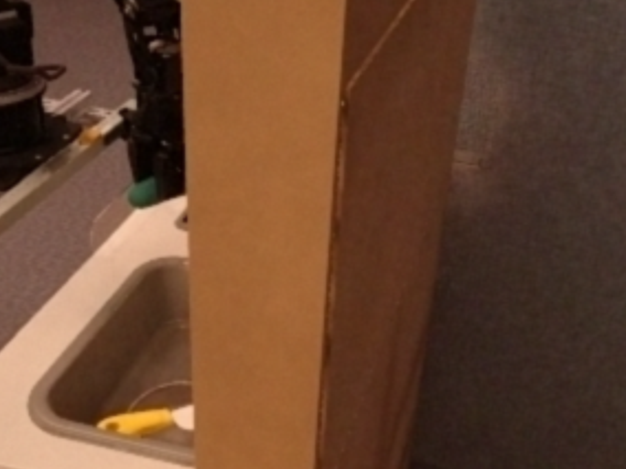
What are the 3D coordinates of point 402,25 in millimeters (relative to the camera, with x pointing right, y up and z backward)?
(55, 128, -559)

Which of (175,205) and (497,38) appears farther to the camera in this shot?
(497,38)

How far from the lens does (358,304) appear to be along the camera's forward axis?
1.955 ft

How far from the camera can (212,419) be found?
1.870 feet

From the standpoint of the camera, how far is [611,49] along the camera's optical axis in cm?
110.4

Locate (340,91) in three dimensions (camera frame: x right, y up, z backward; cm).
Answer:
(1.3, 6.9, -44.0)

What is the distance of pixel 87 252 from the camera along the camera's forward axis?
2050 millimetres

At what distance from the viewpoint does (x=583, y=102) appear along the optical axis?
1146 millimetres

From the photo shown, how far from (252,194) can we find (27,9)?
0.603 metres

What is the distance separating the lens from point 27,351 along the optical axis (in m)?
0.736

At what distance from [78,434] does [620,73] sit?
0.794 meters

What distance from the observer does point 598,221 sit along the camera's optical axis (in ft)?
3.994

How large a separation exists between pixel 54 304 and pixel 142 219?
0.159 metres

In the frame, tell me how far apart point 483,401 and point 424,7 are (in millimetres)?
915

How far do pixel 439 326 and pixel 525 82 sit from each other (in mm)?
409

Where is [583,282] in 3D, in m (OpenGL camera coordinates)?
(0.384, -0.069, -1.269)

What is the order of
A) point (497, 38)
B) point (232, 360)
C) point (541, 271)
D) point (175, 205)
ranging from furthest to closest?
1. point (541, 271)
2. point (497, 38)
3. point (175, 205)
4. point (232, 360)

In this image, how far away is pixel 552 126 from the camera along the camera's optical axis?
46.17 inches

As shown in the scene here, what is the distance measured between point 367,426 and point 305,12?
1.427 ft

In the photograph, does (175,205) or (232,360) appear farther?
(175,205)

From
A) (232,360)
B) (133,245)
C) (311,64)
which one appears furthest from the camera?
(133,245)

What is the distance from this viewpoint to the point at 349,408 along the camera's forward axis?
0.645 metres
